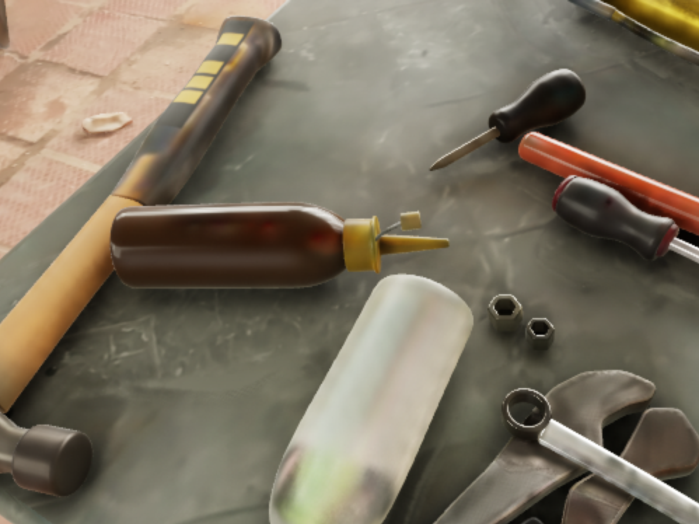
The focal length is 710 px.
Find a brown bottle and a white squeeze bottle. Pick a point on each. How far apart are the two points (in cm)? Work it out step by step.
Brown bottle: pixel (150, 238), depth ≈ 33.6 cm
White squeeze bottle: pixel (378, 390), depth ≈ 27.0 cm
Gap in the image plane ≈ 12.3 cm
Depth gap = 33.6 - 27.0 = 6.6 cm
Distance = √(gap in the image plane² + depth gap²) = √(12.3² + 6.6²) = 14.0 cm
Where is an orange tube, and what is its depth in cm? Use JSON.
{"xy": [661, 199], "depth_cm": 35.3}
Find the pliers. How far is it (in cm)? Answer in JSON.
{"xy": [541, 477], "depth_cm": 27.1}
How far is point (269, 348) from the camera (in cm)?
33.9
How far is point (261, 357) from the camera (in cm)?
33.6
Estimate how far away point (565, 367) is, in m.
0.318
